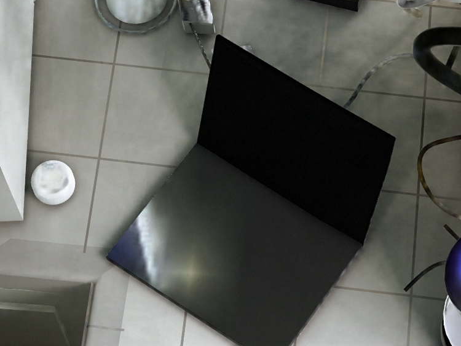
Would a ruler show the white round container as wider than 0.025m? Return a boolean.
true
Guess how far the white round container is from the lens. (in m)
2.51m
